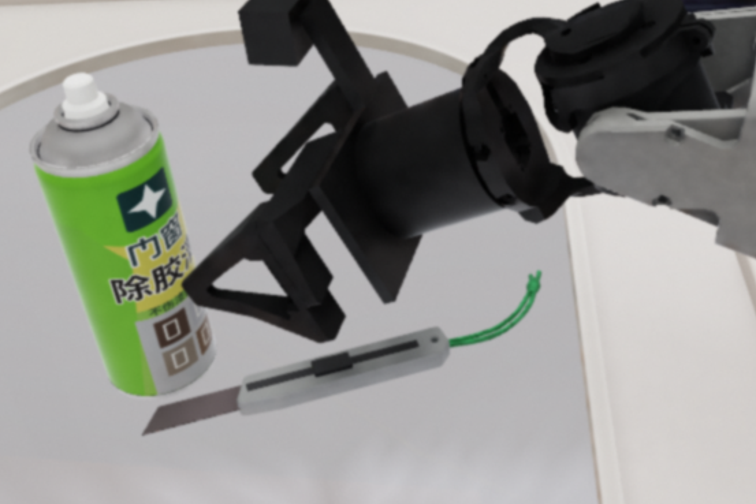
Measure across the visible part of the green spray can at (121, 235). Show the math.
Real span ≈ 6.3 cm
Opposite edges: (65, 255), (183, 213)
Span in the image = √((183 − 65)² + (255 − 213)²) = 125 px
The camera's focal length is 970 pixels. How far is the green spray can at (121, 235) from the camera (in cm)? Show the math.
Distance from the camera = focal length × real span / span in the image = 970 × 6.3 / 125 = 48.9 cm
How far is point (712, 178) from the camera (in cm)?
35.0
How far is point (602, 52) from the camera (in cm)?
36.7
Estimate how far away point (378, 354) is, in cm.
55.2
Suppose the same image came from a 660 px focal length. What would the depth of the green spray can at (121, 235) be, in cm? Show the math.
Distance from the camera = focal length × real span / span in the image = 660 × 6.3 / 125 = 33.3 cm
